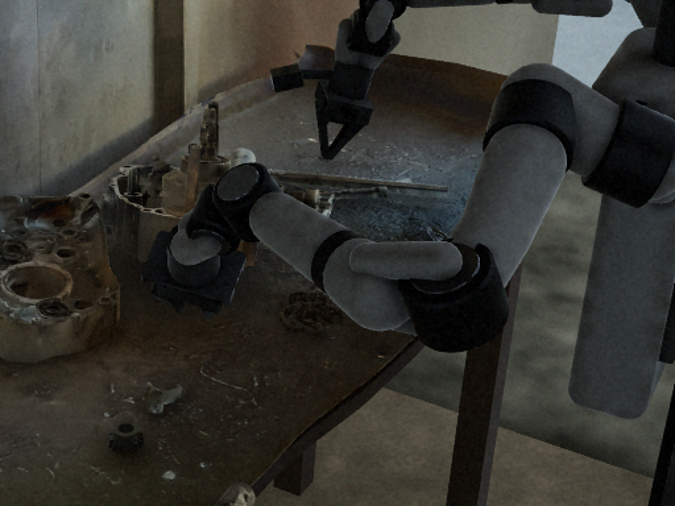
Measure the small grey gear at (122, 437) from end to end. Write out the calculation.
True size ≈ 3.9 cm
Opposite edges: (108, 437), (143, 437)
Size in pixels = 143 - 108 = 35 px
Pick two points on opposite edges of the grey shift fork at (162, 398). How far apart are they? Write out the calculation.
True size ≈ 3.7 cm
Opposite edges: (145, 397), (176, 400)
Size in pixels = sqrt((176 - 145)^2 + (400 - 397)^2) = 31 px
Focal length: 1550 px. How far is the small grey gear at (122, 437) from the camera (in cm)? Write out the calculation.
Depth = focal length * true size / size in pixels = 1550 * 3.9 / 35 = 172.7 cm
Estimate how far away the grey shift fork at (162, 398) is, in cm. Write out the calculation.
Depth = focal length * true size / size in pixels = 1550 * 3.7 / 31 = 185.0 cm
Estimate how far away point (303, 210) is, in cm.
149.3
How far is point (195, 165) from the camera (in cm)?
191.8
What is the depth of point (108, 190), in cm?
203.4
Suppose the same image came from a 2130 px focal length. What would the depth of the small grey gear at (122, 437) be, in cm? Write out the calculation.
Depth = focal length * true size / size in pixels = 2130 * 3.9 / 35 = 237.3 cm
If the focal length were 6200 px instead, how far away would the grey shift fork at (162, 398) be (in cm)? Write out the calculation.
Depth = focal length * true size / size in pixels = 6200 * 3.7 / 31 = 740.0 cm
